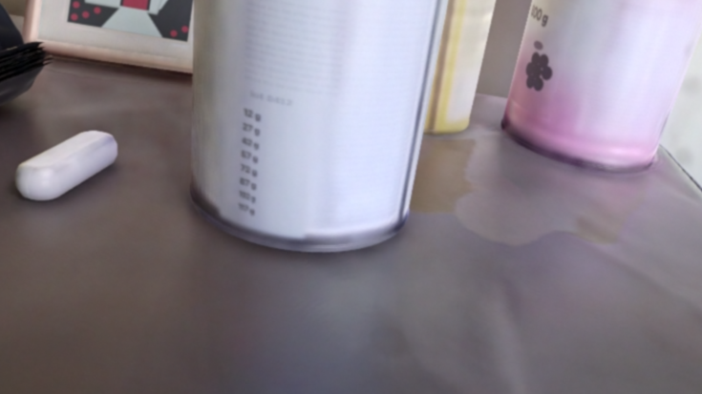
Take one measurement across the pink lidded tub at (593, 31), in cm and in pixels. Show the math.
True size ≈ 12.1 cm
Edge pixels: (524, 32), (686, 70)
Size in pixels = sqrt((686 - 524)^2 + (70 - 32)^2) = 166 px
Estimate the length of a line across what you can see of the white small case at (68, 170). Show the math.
True size ≈ 2.5 cm
Edge pixels: (56, 145), (76, 184)
Size in pixels = sqrt((76 - 56)^2 + (184 - 145)^2) = 44 px
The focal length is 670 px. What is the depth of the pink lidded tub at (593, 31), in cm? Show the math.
Distance from the camera = focal length * true size / size in pixels = 670 * 12.1 / 166 = 48.8 cm
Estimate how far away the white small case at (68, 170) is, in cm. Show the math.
Distance from the camera = focal length * true size / size in pixels = 670 * 2.5 / 44 = 38.1 cm
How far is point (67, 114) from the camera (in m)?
0.445
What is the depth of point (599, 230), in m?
0.420
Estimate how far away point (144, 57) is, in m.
0.536
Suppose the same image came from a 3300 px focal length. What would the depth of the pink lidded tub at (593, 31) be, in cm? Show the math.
Distance from the camera = focal length * true size / size in pixels = 3300 * 12.1 / 166 = 240.5 cm
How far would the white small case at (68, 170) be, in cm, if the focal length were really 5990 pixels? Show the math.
Distance from the camera = focal length * true size / size in pixels = 5990 * 2.5 / 44 = 340.3 cm
